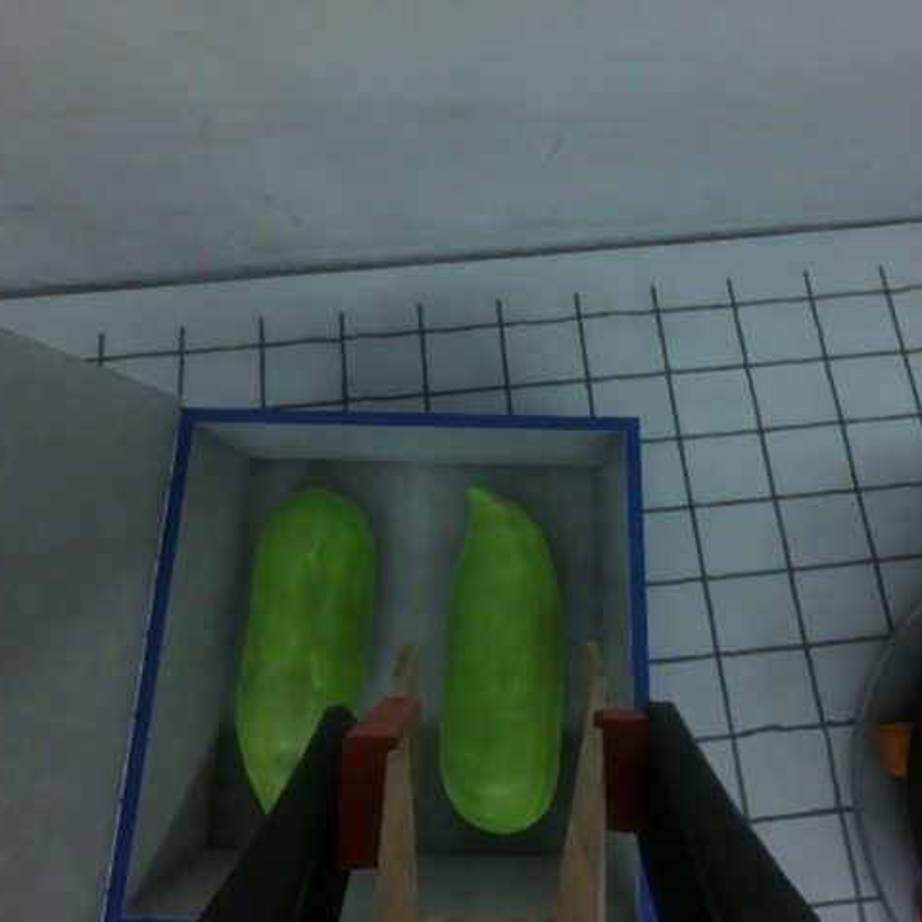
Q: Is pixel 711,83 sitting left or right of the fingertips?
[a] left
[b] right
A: b
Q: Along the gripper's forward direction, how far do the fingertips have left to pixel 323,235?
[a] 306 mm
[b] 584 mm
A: a
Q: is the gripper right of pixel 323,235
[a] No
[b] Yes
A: b
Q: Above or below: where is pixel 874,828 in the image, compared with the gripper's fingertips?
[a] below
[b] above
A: a
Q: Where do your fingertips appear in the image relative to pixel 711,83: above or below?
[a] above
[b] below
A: b
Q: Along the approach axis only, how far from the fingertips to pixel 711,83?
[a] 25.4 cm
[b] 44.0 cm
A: a
